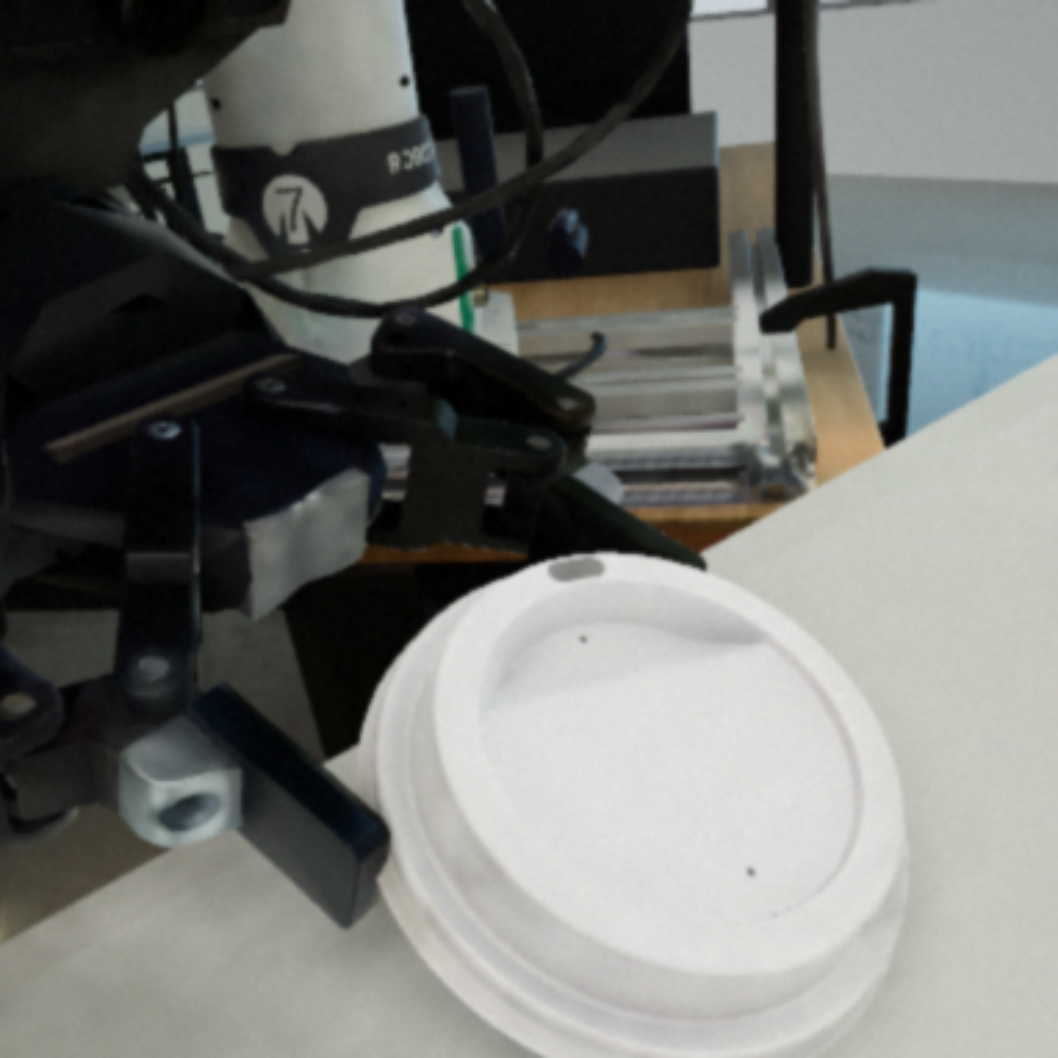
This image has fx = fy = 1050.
> Let's figure out how wide the white lid is. Give it in inches. Roughly is fine. Digits only.
3
> Quick one: depth of the white lid in inches? Roughly is fine. Digits only.
5
